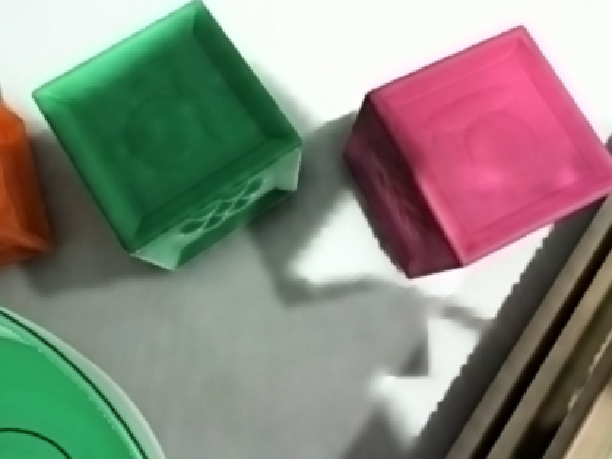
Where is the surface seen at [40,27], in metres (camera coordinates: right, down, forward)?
(-0.107, -0.083, 0.185)

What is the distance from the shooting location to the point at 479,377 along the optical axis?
0.173 m

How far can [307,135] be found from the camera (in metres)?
0.184

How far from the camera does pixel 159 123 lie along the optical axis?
12.8 cm

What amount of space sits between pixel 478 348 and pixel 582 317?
38mm

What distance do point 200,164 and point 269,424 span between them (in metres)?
0.094

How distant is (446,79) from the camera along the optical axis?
13.3 cm

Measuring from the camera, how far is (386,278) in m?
0.177

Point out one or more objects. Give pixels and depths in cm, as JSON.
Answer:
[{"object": "green block", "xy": [176, 113], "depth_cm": 12.9}, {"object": "magenta toy block", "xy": [495, 119], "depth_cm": 13.2}]

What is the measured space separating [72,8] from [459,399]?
0.212 metres

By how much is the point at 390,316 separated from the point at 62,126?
123mm

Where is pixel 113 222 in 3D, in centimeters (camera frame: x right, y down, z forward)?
(-4.9, -0.3, 12.1)

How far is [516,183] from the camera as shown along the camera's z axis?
13.0 cm

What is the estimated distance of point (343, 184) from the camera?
0.181 metres

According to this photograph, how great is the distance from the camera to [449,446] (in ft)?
0.556
